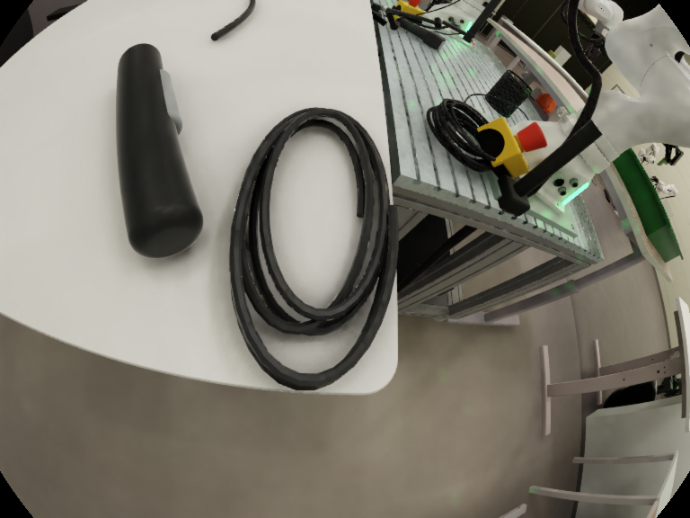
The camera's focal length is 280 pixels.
1. Please report the distance between the lens and the coiled cable seen at (267, 166). In millimetres, please.
148
2. Would you say the handheld enabling switch seen at (151, 109) is behind the tub seen at (634, 176), depth-wise, from the camera's view?
No.
3. Estimate how far from the lens the spot at pixel (500, 321) is. In millimetres, please.
1207
4. Can you tell how far the spot at pixel (252, 397) is from the camera in millimetres?
801
